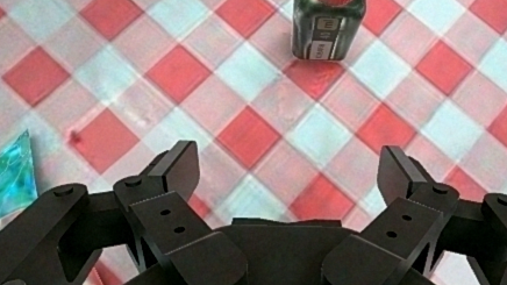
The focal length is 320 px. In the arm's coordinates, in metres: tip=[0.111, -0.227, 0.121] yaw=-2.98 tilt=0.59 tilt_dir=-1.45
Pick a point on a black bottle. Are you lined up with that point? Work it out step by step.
Black bottle: at (323, 31)
Where the gripper would land: (285, 176)
Error right in the image ≈ 0.024 m
Error up in the image ≈ 0.097 m
Image right, in the arm's axes = (cos(yaw), sin(yaw)) = (cos(-2.98), sin(-2.98)) = (-0.987, -0.161)
Image up, in the arm's axes = (-sin(yaw), cos(yaw)) = (0.161, -0.987)
Move = error right × image right + error up × image up = 0.024 × (-0.987, -0.161) + 0.097 × (0.161, -0.987) = (-0.008, -0.100) m
New position = tip + move = (0.111, -0.227) + (-0.008, -0.100) = (0.103, -0.327) m
Length of the move = √((-0.008)² + (-0.100)²) = 0.100 m
Lined up (within 0.02 m)? 0.100 ≥ 0.02, so no
